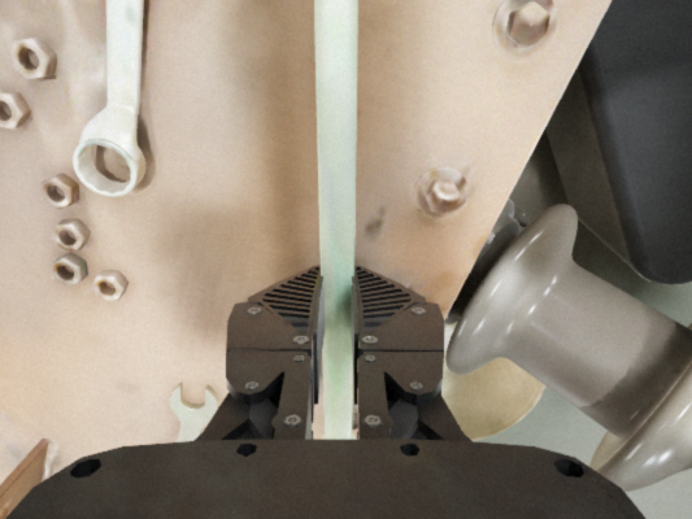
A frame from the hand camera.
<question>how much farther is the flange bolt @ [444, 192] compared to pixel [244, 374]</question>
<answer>9.1 cm</answer>
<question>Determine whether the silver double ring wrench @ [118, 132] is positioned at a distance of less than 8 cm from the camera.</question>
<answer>No</answer>
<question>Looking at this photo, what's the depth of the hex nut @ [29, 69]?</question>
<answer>19.0 cm</answer>
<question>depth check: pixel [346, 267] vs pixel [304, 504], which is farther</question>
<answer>Pixel [346, 267]</answer>
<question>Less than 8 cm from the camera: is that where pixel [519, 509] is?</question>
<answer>Yes</answer>
